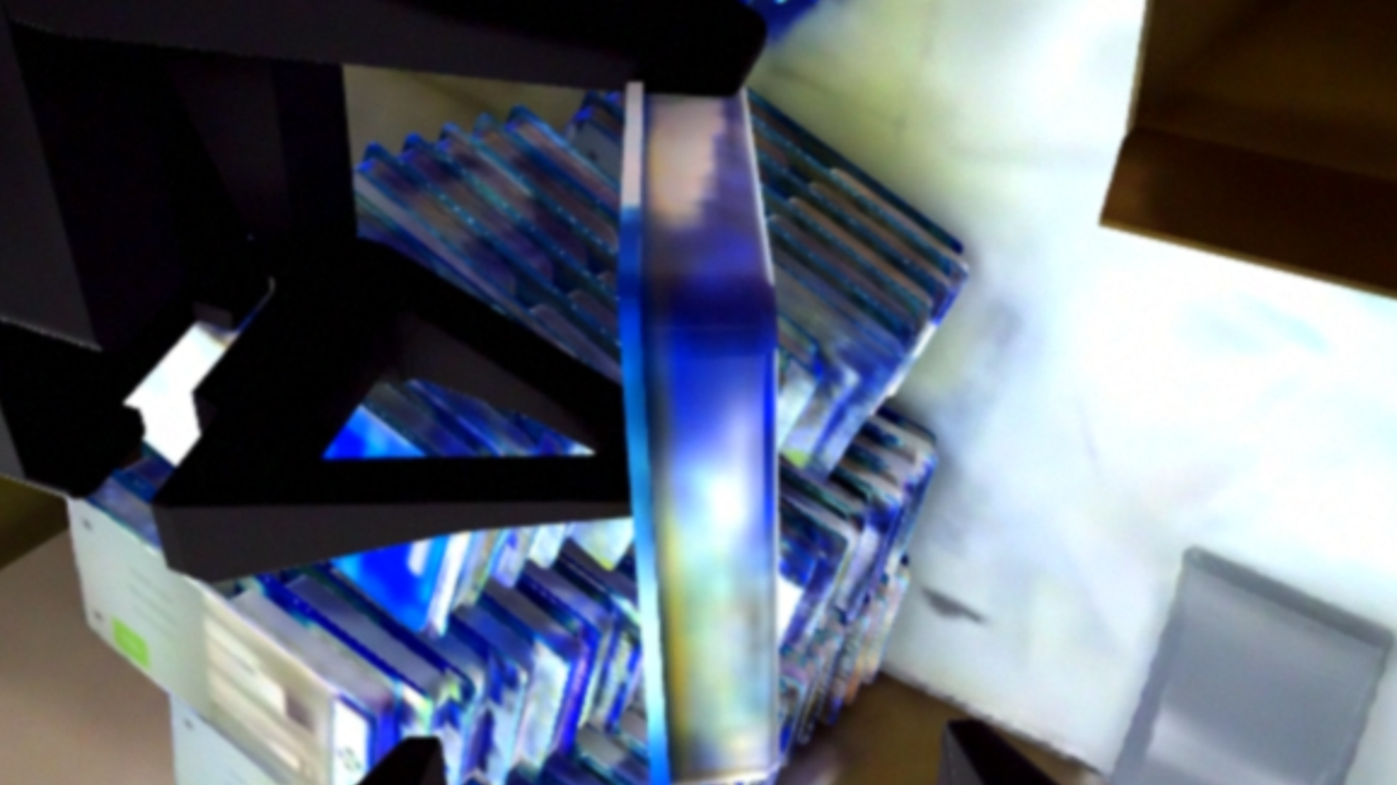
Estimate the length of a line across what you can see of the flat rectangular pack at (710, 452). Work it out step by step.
True size: about 1.4 cm
Edges: (628, 457), (777, 449)
Apparent size = sqrt((777 - 628)^2 + (457 - 449)^2) = 149 px
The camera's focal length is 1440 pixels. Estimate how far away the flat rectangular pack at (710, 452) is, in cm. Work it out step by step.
Distance from the camera = focal length * true size / apparent size = 1440 * 1.4 / 149 = 13.5 cm
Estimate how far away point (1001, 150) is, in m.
0.510
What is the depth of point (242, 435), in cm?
22.0
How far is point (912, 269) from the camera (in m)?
0.513
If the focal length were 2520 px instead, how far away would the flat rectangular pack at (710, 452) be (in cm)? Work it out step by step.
Distance from the camera = focal length * true size / apparent size = 2520 * 1.4 / 149 = 23.7 cm
